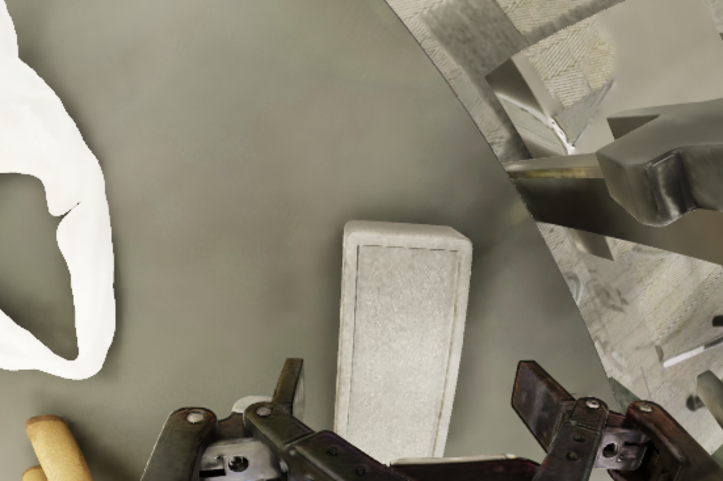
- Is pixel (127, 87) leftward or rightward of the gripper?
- Left
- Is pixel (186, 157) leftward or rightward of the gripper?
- Left
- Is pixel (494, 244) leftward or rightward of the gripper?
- Right
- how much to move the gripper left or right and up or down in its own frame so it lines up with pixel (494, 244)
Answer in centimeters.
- Right by 4.3 cm / up by 4.8 cm
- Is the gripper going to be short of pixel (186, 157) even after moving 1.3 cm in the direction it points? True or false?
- True
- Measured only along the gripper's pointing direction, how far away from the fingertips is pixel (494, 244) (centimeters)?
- 2.7 cm
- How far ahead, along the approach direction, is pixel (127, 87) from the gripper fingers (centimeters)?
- 2.7 cm
